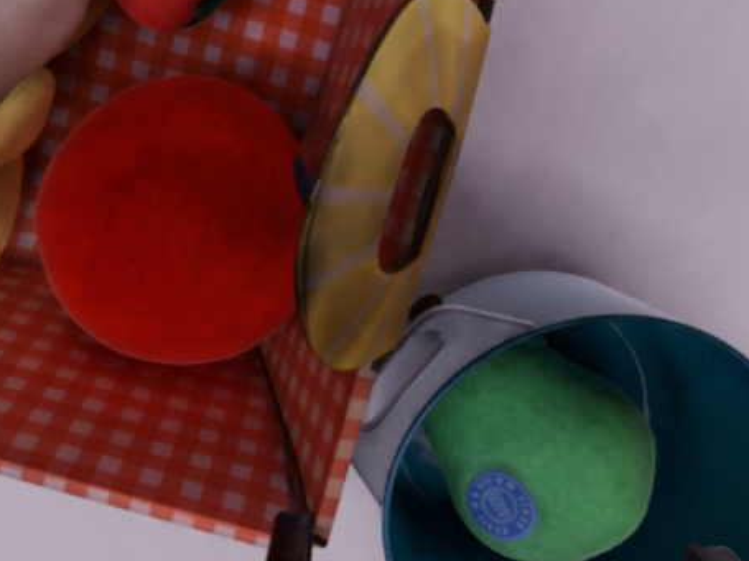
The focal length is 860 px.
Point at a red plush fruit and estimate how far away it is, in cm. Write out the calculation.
Pixel: (178, 193)
Edges: (151, 361), (189, 75)
Apparent span = sqrt((189 - 151)**2 + (361 - 75)**2) = 289 px
Physical span ~ 7.7 cm
Depth = focal length * physical span / apparent span = 860 * 7.7 / 289 = 22.9 cm
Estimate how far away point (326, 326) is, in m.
0.172
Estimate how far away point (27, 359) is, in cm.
23.9
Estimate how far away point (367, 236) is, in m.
0.173
